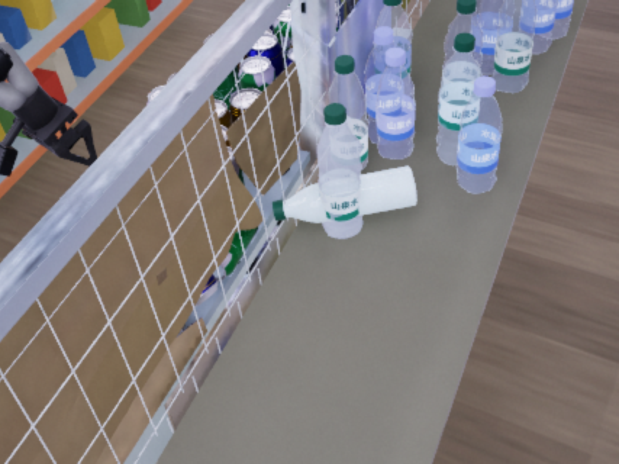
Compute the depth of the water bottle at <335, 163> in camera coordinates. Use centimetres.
107.6 cm, roughly.
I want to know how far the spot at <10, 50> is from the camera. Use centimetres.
Close to 108.6 cm.
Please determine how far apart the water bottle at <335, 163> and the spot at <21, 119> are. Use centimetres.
approx 46.5 cm
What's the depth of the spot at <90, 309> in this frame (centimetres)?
The camera is 84.2 cm from the spot at <90, 309>.
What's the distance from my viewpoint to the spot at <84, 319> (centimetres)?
That's 83.6 cm.
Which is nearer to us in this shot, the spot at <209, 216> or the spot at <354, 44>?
The spot at <209, 216> is nearer.
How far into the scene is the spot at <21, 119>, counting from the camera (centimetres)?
Approximately 111.2 cm.
